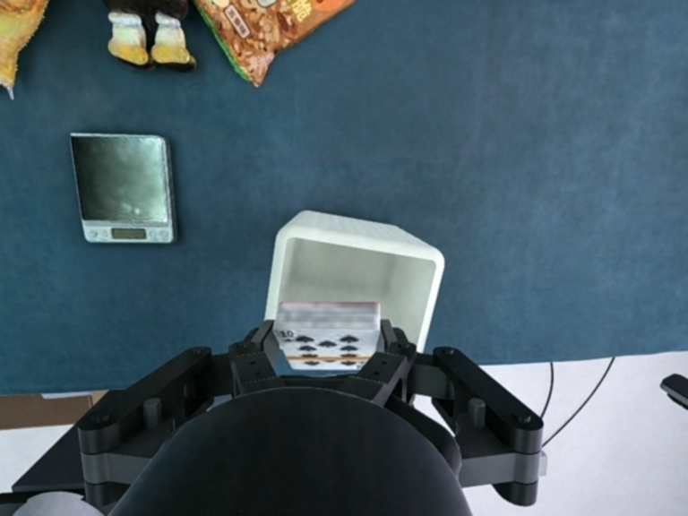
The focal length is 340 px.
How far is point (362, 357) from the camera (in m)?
0.222
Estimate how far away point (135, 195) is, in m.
0.401
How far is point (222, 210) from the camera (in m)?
0.429
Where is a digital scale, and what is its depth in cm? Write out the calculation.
Position in the image: (109, 176)
Opposite edges: (119, 134), (128, 242)
Size in pixels = √((128 − 119)² + (242 − 134)²) = 108 px
Real size ≈ 12.6 cm
Depth = focal length × real size / size in pixels = 340 × 12.6 / 108 = 39.7 cm
